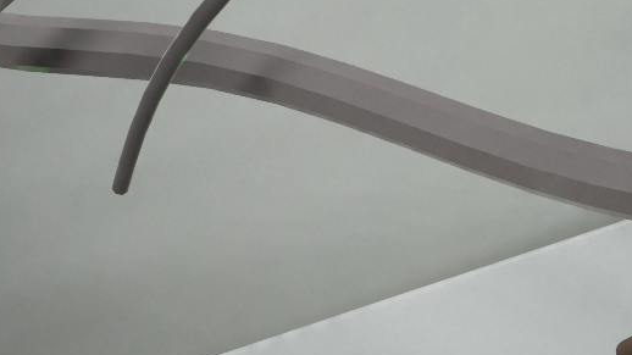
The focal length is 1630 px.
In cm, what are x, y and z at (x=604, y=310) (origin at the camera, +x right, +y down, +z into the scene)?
(4.8, 2.2, 26.9)

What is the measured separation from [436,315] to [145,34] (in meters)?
0.068

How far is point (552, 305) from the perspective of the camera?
271mm

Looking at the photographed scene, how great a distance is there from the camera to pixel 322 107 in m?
0.262

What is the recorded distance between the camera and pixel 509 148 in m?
0.244

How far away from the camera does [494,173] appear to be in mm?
247

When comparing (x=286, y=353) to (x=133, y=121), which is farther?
(x=286, y=353)

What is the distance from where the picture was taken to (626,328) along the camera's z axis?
267mm

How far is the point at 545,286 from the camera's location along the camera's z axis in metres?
0.272

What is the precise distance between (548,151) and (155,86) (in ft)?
0.192

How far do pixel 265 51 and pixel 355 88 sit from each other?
18 mm

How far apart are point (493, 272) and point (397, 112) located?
0.037m

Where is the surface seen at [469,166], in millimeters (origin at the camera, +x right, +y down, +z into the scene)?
(23, -2, 249)

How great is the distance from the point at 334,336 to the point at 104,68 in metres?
0.060

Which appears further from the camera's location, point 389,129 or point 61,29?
point 61,29

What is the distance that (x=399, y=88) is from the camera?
0.842ft

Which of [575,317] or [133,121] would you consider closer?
[133,121]

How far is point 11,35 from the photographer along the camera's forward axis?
11.20 inches

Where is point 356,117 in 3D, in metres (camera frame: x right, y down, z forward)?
(0.006, -0.009, 0.259)

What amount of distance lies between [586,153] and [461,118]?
0.021 meters

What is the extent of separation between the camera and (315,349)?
273 millimetres
